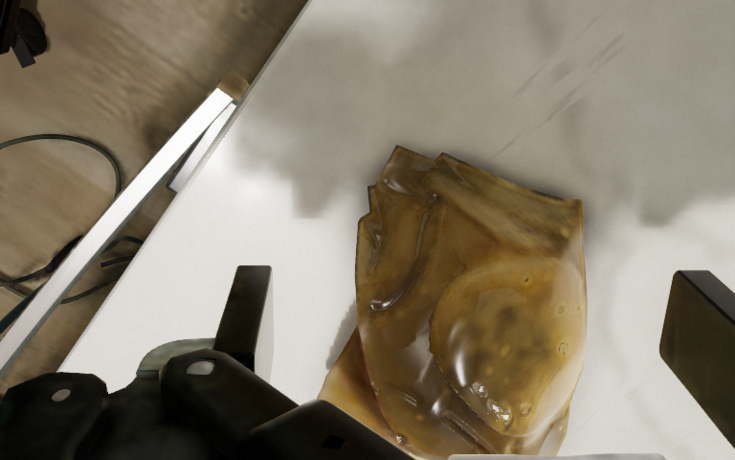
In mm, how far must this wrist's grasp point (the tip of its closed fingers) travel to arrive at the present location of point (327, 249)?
47

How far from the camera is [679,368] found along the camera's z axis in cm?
15.4

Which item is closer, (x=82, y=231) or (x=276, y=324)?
(x=276, y=324)

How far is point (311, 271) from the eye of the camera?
0.206 metres

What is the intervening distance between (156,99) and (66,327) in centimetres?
43.1

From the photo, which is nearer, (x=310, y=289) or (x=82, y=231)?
(x=310, y=289)

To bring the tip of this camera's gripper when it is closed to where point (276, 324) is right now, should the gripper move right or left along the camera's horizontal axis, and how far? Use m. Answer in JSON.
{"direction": "left", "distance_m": 0.048}

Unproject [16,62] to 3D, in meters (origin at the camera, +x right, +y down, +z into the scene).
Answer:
(-0.516, -0.246, 1.077)

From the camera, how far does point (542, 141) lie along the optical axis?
193 millimetres

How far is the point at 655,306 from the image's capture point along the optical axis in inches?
8.33

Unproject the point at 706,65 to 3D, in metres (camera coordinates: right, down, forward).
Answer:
(0.086, -0.042, 0.186)

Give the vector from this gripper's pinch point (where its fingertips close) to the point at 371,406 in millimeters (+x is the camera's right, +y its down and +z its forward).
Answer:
(-21, 33, 18)

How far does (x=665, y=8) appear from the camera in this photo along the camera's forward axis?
181 mm

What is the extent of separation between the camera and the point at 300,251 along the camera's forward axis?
0.203 meters

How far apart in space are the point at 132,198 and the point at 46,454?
21.7cm

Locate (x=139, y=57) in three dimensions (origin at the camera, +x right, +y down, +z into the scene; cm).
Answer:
(-33.6, -25.3, 107.7)

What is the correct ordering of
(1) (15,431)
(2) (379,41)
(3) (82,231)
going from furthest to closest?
(3) (82,231)
(2) (379,41)
(1) (15,431)

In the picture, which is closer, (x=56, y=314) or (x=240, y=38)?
(x=240, y=38)

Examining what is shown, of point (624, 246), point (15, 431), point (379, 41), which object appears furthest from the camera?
point (624, 246)

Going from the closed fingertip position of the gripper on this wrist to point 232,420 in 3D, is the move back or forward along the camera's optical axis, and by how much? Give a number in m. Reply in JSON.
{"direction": "back", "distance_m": 0.074}

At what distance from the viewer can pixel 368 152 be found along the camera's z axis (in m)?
0.193

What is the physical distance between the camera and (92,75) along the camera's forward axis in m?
1.085

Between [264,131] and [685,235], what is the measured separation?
119 mm

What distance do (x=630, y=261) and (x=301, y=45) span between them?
10.8cm

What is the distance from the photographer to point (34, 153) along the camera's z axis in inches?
44.39

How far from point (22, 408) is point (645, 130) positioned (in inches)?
6.30

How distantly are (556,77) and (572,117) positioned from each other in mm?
12
